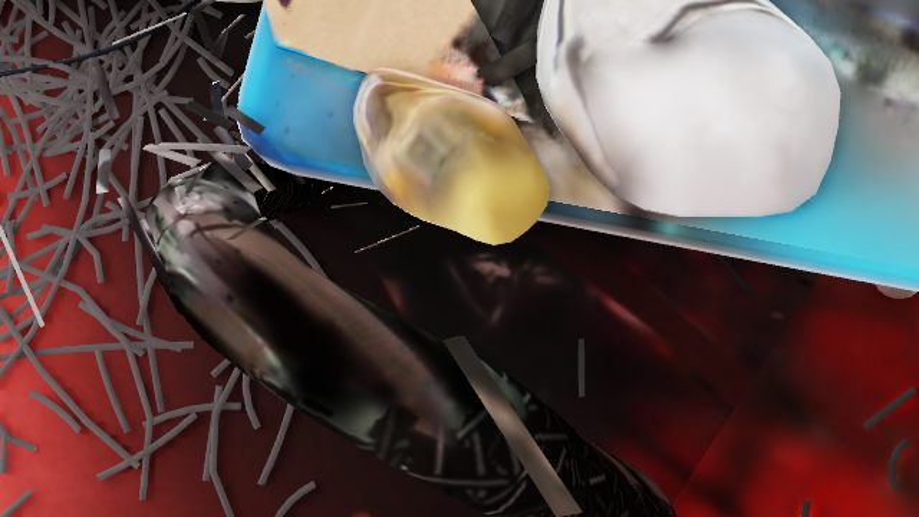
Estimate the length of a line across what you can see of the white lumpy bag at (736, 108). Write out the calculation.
True span ≈ 18.0 cm
Edges: (545, 108), (840, 108)
Span in pixels = 840 - 545 = 295 px
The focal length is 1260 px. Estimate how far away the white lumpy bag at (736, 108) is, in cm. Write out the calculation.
Distance from the camera = focal length × true span / span in pixels = 1260 × 18.0 / 295 = 76.9 cm
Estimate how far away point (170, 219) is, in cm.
89.4
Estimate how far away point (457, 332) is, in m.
1.307
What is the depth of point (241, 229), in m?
0.856
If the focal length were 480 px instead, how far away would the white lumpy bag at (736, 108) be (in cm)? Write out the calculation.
Distance from the camera = focal length × true span / span in pixels = 480 × 18.0 / 295 = 29.3 cm
